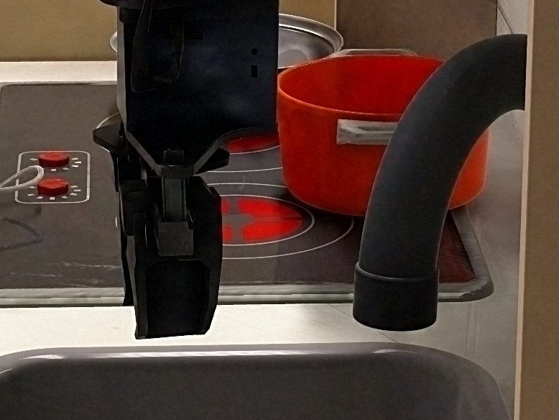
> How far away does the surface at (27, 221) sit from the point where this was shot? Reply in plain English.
The surface at (27, 221) sits 109.2 centimetres from the camera.
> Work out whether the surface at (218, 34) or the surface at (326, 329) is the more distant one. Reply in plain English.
Of the surface at (218, 34) and the surface at (326, 329), the camera is farther from the surface at (326, 329).
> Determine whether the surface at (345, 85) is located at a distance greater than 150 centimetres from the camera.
nope
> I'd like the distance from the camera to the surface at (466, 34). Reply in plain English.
The camera is separated from the surface at (466, 34) by 128.4 centimetres.
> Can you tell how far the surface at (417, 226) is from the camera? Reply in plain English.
The z-distance from the camera to the surface at (417, 226) is 75.5 centimetres.
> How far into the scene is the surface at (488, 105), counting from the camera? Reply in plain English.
Looking through the camera, the surface at (488, 105) is about 76.4 centimetres away.
